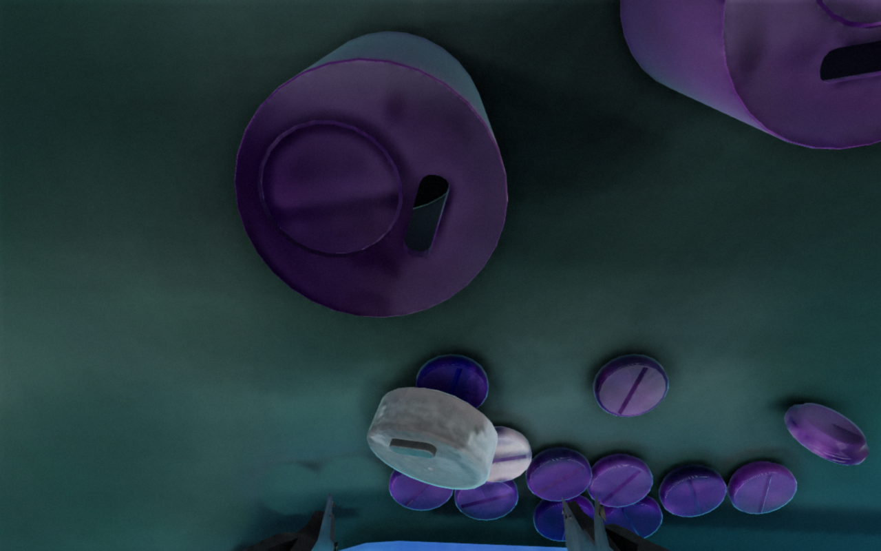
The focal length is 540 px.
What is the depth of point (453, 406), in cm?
9.1
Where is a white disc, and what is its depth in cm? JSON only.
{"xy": [430, 441], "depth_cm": 9.0}
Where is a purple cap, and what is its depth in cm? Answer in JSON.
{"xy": [327, 122], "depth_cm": 5.1}
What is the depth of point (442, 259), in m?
0.057
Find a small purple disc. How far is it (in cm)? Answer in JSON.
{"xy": [634, 389], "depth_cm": 9.9}
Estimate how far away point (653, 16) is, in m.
0.061
